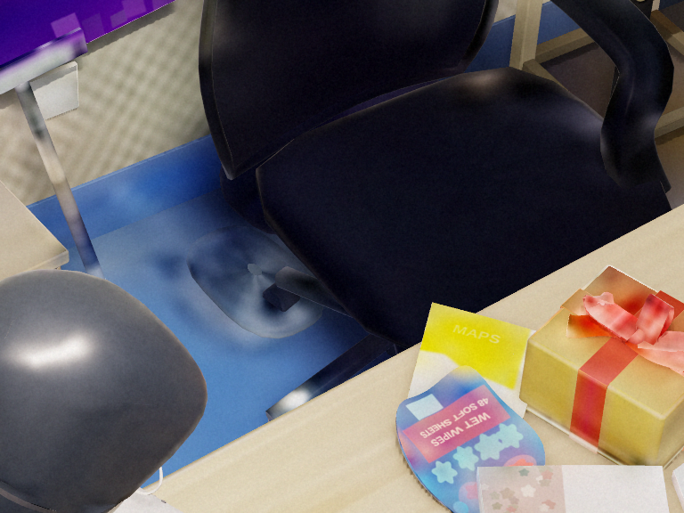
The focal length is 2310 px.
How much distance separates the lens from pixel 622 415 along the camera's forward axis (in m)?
2.761

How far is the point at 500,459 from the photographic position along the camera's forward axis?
280.2 cm

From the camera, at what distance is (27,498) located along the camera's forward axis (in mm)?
1703

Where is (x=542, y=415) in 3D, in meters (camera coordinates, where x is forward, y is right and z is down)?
(2.861, 0.249, 0.197)

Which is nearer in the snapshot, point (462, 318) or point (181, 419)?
point (181, 419)

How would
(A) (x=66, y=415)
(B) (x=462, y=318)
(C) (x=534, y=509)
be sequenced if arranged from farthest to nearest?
(B) (x=462, y=318) > (C) (x=534, y=509) > (A) (x=66, y=415)

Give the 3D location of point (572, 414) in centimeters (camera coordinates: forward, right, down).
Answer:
(282.2, 28.1, 19.3)

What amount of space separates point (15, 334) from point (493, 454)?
1225 millimetres

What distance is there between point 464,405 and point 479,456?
7.5 centimetres

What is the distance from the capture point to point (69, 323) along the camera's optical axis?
5.515 ft

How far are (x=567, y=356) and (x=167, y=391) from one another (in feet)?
3.696

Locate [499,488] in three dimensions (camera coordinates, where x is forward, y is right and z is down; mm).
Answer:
(2749, 187, 276)

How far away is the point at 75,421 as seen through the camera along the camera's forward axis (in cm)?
167.8

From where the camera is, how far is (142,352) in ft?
5.612

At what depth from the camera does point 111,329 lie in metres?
1.696

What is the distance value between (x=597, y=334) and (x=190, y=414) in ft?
3.690

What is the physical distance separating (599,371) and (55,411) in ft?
3.983

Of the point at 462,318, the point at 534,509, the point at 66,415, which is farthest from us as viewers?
the point at 462,318

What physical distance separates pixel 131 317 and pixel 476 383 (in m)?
1.196

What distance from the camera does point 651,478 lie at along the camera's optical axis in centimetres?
276.5

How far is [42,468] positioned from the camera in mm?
1689

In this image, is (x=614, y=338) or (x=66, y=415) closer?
(x=66, y=415)

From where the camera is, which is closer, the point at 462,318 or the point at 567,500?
the point at 567,500
